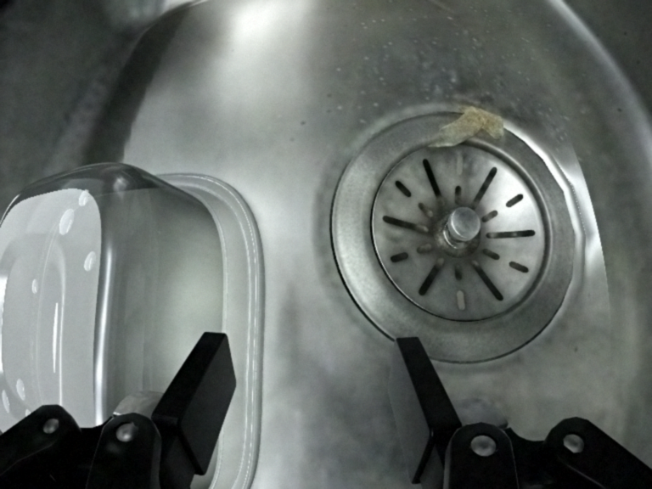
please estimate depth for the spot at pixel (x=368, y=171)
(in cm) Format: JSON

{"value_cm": 12.4}

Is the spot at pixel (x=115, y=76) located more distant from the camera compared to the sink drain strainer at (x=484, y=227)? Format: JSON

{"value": true}

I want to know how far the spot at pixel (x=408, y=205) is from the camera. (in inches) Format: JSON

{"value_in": 5.1}

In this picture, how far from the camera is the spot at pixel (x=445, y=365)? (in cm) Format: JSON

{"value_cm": 9.7}

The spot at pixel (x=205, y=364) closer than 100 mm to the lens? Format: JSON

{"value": true}

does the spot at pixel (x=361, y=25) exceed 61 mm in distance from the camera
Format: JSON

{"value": true}

